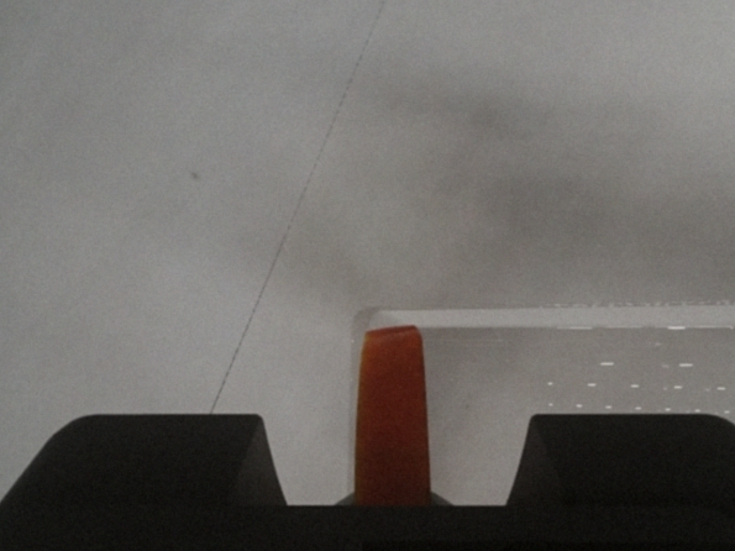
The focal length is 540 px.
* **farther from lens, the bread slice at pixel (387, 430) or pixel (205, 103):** Pixel (205, 103)
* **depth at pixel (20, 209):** 48.2 cm
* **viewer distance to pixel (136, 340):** 40.9 cm
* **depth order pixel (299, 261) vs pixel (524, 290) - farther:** Pixel (299, 261)
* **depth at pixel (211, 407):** 37.5 cm
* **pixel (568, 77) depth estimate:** 31.8 cm
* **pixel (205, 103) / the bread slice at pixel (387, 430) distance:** 36.1 cm
